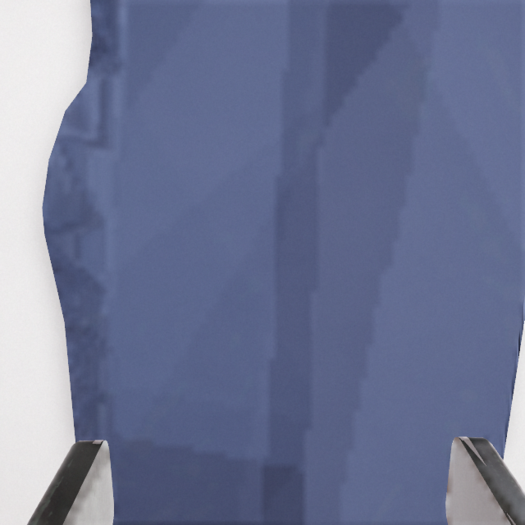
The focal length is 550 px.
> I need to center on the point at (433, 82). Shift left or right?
right
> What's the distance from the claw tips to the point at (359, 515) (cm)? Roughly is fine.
19
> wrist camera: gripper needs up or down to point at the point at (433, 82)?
up
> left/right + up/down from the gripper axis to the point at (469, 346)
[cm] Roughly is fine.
right: 10, down: 4
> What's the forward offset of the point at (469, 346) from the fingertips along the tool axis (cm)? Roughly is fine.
14
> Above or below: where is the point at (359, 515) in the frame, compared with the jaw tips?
below
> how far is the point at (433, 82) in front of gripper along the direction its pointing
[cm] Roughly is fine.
14
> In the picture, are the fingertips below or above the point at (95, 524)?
above
